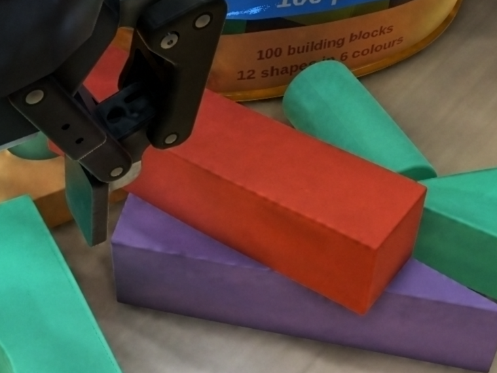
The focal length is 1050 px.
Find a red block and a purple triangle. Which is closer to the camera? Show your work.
Red block: pixel (347, 198), depth ≈ 36.4 cm
Purple triangle: pixel (172, 263), depth ≈ 40.4 cm
Comparison: 36.4 < 40.4
Closer: red block
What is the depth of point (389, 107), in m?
0.51
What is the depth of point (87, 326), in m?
0.38
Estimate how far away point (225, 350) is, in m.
0.41
